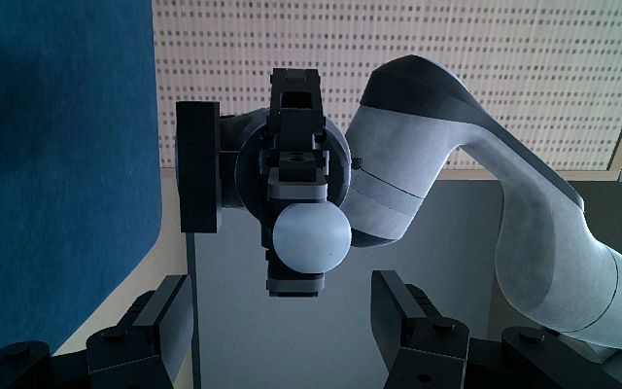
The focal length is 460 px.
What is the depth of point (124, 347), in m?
0.10
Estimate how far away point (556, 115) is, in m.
1.18
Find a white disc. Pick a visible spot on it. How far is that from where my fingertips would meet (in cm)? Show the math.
Where the fingertips would meet: at (282, 302), depth ≈ 15.0 cm
White disc: at (314, 234), depth ≈ 17.0 cm
Ahead = object depth − fingertip depth = 17.0 − 15.0 = 2.0 cm
Right of the fingertips ≈ 1.0 cm
Down from the fingertips ≈ -2.0 cm
Straight-line distance = √(ahead² + right² + down²) = √(2.0² + 1.0² + (-2.0)²) = 3.0 cm
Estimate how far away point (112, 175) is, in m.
0.62
